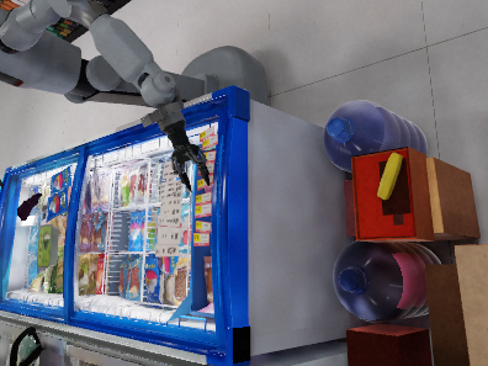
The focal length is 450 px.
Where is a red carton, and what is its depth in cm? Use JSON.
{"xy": [381, 344], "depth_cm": 144.4}
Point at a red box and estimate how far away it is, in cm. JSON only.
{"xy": [385, 219], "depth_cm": 129.9}
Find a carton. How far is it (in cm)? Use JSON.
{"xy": [455, 212], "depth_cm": 139.0}
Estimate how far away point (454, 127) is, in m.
1.653
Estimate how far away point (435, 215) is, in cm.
131.6
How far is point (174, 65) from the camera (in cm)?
301.2
